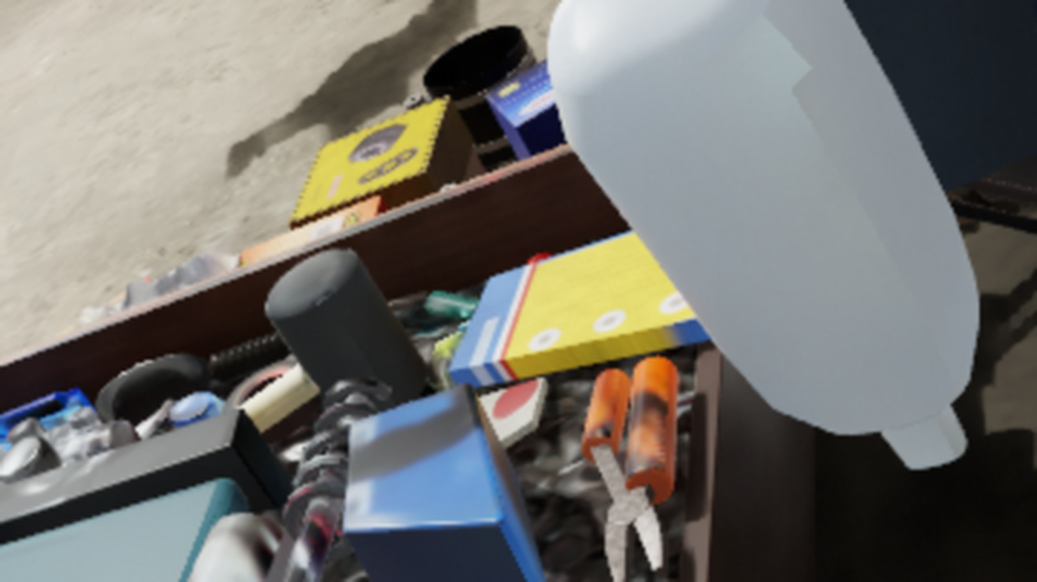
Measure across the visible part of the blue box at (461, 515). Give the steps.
Physical size: about 8.7 cm
Endpoints: (351, 546), (523, 499)
Size in the image = sqrt((523 - 351)^2 + (546 - 499)^2) = 178 px
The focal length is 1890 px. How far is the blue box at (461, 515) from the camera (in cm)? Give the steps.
Distance from the camera = focal length * physical size / size in the image = 1890 * 8.7 / 178 = 92.4 cm
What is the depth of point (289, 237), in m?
1.441
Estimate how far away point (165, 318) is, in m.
1.296
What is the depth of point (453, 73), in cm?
160.6
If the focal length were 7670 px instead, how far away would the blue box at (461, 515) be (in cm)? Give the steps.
Distance from the camera = focal length * physical size / size in the image = 7670 * 8.7 / 178 = 374.9 cm
